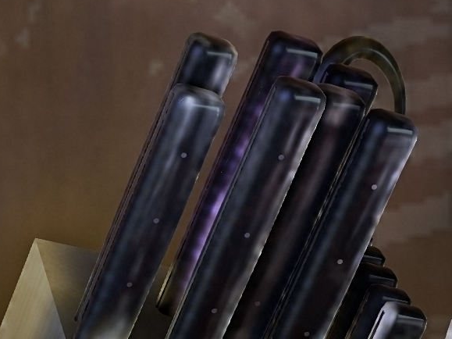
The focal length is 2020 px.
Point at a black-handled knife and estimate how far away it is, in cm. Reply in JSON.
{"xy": [264, 198], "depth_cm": 68.7}
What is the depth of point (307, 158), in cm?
70.3
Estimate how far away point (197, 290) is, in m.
0.70
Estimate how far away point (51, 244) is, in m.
0.79
